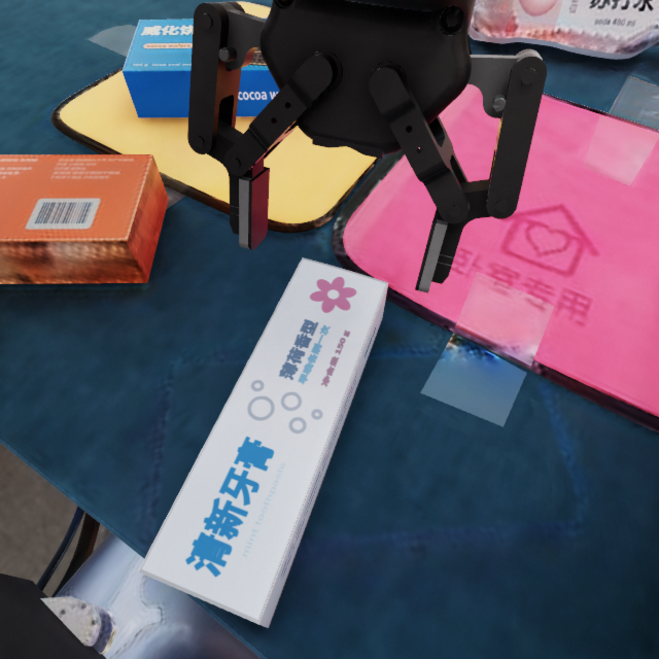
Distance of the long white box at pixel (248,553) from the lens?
0.210 m

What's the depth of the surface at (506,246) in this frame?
0.362 m

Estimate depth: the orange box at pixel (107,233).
0.312 m

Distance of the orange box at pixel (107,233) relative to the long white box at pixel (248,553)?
0.218 m

